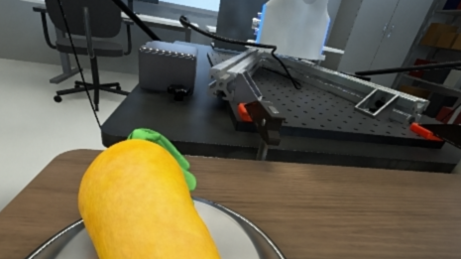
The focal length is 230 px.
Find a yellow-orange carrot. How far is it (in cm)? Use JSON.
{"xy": [130, 241], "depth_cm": 6.7}
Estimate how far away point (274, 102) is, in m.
0.359
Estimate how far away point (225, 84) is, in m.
0.319
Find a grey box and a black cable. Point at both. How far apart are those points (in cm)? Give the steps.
Grey box: at (155, 70), depth ≈ 33.3 cm
Black cable: at (231, 41), depth ≈ 23.6 cm
Gap in the image plane ≈ 10.9 cm
Depth gap = 33.3 − 23.6 = 9.7 cm
Distance = √(gap in the image plane² + depth gap²) = √(10.9² + 9.7²) = 14.6 cm
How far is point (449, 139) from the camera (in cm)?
29.8
